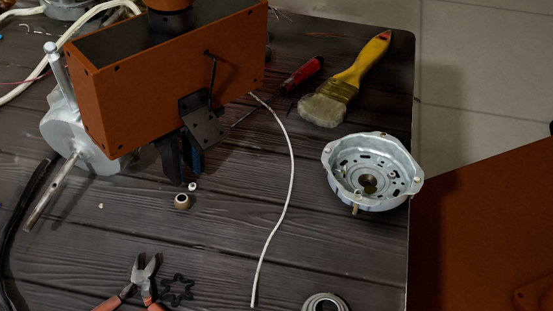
Seen from the camera, pixel 470,203 lies at a depth of 77.3 cm.
The estimated depth of the silver motor near 74,141 from the camera is 51.9 cm.
For the yellow handled brush near 319,112 versus the red handled cutting pliers near 145,275, the deeper object is the yellow handled brush.
The camera sees the cable near 0,242 at a depth of 49.3 cm.
